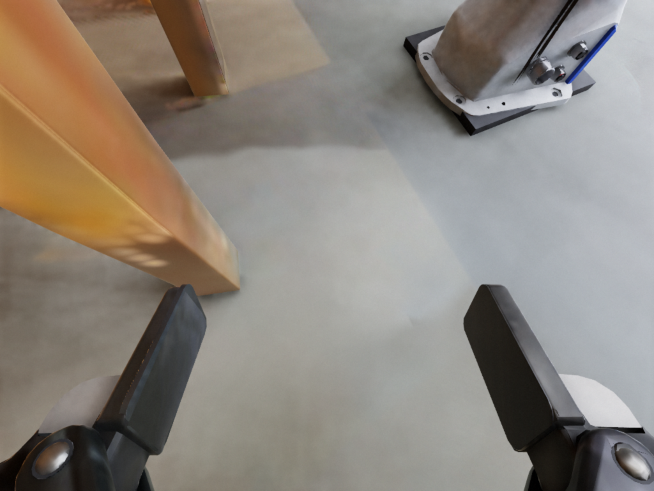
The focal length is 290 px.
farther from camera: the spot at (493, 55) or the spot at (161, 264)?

I think the spot at (493, 55).

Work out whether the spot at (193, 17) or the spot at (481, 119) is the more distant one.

The spot at (481, 119) is farther.

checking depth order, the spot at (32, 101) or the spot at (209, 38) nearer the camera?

Should be the spot at (32, 101).

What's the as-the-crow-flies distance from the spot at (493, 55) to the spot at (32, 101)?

About 405 mm.

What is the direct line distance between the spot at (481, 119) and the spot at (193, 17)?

Looks like 336 mm.

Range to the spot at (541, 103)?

Roughly 379 mm.

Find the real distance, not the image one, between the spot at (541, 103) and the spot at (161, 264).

I get 468 mm.

